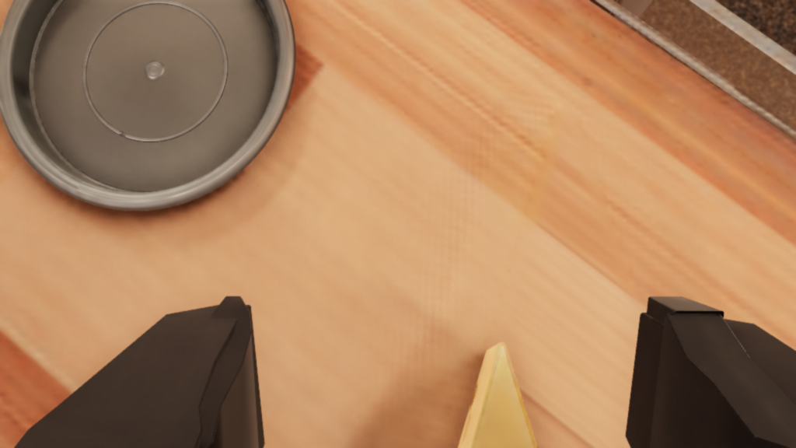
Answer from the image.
**how far till the fingertips are even with the yellow cheese wedge
[cm]**
2.0

**Determine if the end effector, advanced 6.8 centimeters along its pointing direction, would still be short of pixel (459, 390).**
No

**Fingertips: closer than 9 centimeters to pixel (472, 305)?**
Yes

**Self-check: in my camera frame, up or down to aim at the yellow cheese wedge?**
down

**Vertical misalignment, gripper frame, to pixel (471, 80): how much and which way? [cm]**
up: 2.9

**Work out how much the end effector should move sideways and vertically to point at pixel (459, 390). [cm]**
right: 0.6, then down: 3.1

**how far away is pixel (471, 80) from the camera in this shot
[cm]**
17.5

**Which way is the yellow cheese wedge from the fingertips, left or right, and how far? [cm]**
right: 0.9

